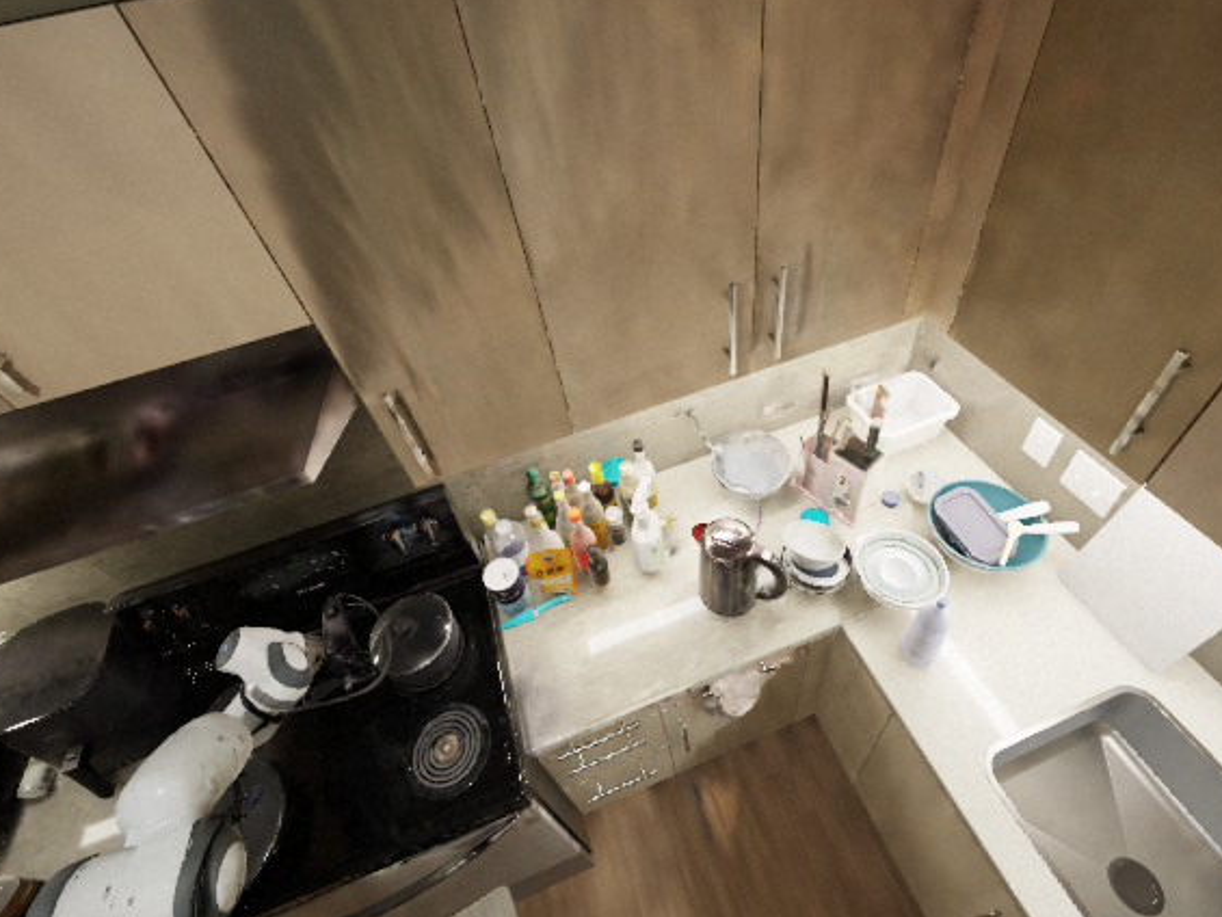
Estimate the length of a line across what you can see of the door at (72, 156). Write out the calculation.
True span ≈ 40.7 cm
Opposite edges: (33, 19), (136, 374)
Span in pixels = √((136 − 33)² + (374 − 19)²) = 370 px
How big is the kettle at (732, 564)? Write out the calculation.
True span ≈ 18.3 cm
Opposite edges: (699, 573), (774, 554)
Span in pixels = √((774 − 699)² + (573 − 554)²) = 77 px
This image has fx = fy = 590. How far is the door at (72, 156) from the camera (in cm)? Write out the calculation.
Distance = focal length × true span ÷ span in pixels = 590 × 40.7 ÷ 370 = 64.9 cm
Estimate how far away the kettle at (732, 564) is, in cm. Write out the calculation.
Distance = focal length × true span ÷ span in pixels = 590 × 18.3 ÷ 77 = 140.2 cm
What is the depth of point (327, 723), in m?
1.337
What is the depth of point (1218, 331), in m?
0.742
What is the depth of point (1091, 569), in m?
1.326
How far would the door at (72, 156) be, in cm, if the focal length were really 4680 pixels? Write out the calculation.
Distance = focal length × true span ÷ span in pixels = 4680 × 40.7 ÷ 370 = 514.8 cm
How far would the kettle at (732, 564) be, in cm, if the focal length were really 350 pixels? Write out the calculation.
Distance = focal length × true span ÷ span in pixels = 350 × 18.3 ÷ 77 = 83.2 cm
